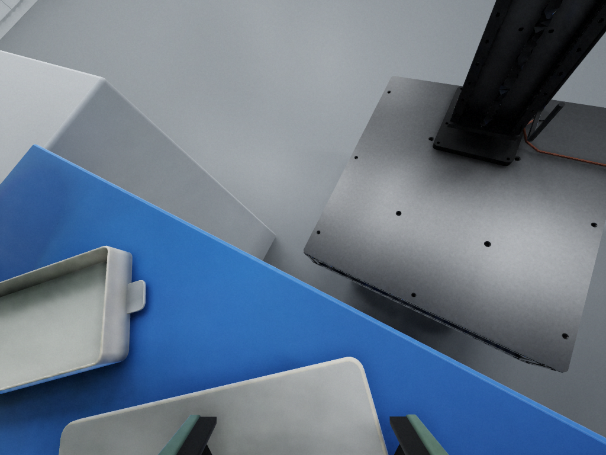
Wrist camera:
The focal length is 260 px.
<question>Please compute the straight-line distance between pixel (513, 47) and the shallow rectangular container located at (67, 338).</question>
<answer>~722 mm</answer>
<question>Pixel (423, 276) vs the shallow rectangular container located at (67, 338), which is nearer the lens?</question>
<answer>The shallow rectangular container located at (67, 338) is in front.</answer>
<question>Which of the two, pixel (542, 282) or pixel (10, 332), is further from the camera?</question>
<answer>That would be pixel (542, 282).</answer>
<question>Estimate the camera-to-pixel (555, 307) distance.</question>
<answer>About 473 mm.</answer>
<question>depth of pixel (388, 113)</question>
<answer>Its depth is about 705 mm.</answer>
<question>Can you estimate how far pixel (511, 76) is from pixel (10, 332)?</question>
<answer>That's roughly 761 mm.</answer>
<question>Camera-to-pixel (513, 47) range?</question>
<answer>Roughly 440 mm.</answer>
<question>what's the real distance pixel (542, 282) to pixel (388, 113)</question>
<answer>It comes to 521 mm.</answer>
